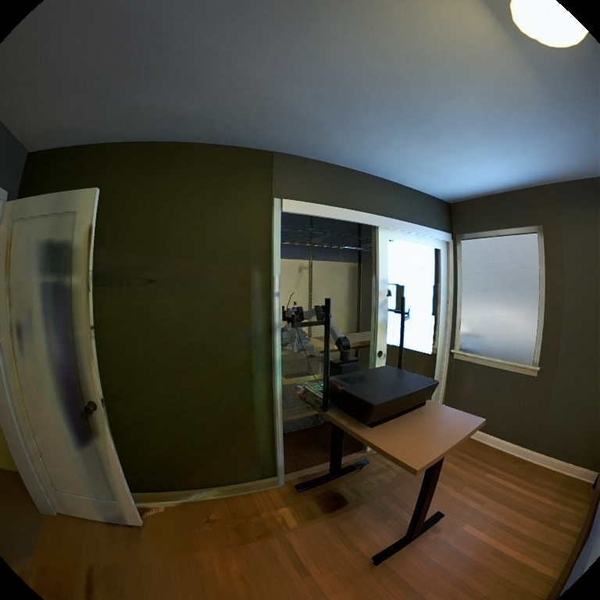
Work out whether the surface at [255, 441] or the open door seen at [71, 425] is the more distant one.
The surface at [255, 441].
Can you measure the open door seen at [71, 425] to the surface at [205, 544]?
3.4 ft.
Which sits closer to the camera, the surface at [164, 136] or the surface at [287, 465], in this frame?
The surface at [164, 136].
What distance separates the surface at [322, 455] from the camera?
7.2 ft.
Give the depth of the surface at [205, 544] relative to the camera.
3.6 ft.
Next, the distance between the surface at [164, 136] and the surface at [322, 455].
9.1 ft.
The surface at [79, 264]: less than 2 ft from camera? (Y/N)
N.
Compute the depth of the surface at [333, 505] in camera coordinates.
5.0 ft.
